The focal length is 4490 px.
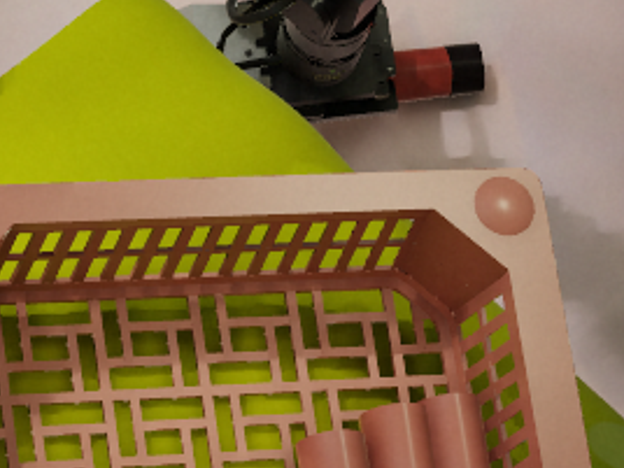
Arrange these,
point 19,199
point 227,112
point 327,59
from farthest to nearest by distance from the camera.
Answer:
point 327,59 > point 227,112 > point 19,199

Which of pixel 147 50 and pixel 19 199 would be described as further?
pixel 147 50

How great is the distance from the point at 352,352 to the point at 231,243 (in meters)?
0.096

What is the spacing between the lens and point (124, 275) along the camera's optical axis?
2384mm

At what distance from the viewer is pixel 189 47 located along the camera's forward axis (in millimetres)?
2562

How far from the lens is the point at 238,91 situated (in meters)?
2.541

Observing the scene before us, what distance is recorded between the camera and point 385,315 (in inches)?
95.61

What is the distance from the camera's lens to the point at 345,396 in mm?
2409

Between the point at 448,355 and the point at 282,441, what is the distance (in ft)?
0.358

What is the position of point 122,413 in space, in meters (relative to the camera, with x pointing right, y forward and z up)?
(-0.100, 2.369, -0.095)

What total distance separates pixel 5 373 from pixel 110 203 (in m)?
0.110

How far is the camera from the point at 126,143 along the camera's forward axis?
2.514m

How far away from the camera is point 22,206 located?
2.306 metres

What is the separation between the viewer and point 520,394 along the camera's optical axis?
2.361m

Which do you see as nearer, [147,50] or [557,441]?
[557,441]

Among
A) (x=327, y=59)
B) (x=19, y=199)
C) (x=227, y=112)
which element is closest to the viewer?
(x=19, y=199)

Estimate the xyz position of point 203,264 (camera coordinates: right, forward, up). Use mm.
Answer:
(-58, 2384, -16)

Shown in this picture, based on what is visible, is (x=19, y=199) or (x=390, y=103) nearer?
(x=19, y=199)

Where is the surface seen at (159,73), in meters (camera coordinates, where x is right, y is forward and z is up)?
(-0.086, 2.544, 0.091)

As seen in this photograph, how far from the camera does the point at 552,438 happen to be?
2.343 metres

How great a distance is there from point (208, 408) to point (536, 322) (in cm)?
18.0

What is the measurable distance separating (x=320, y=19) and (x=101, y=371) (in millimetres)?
518

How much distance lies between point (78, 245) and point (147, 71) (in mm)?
151
